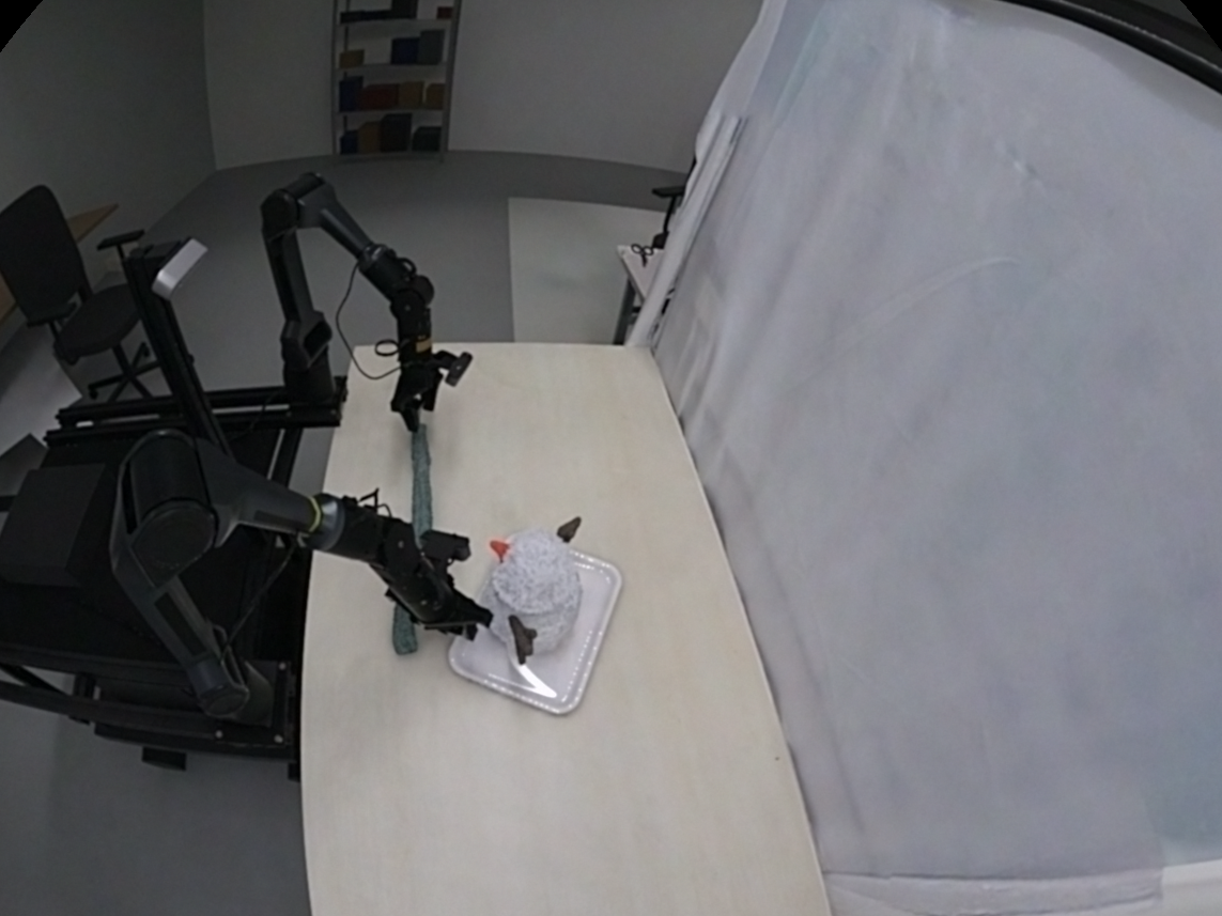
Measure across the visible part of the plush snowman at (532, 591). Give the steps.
Real span: about 13.9 cm
Opposite edges: (484, 593), (583, 590)
Apparent span = sqrt((583 - 484)^2 + (593 - 590)^2) = 99 px
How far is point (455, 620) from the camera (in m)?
0.63
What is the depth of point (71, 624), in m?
0.54
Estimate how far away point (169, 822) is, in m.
0.89
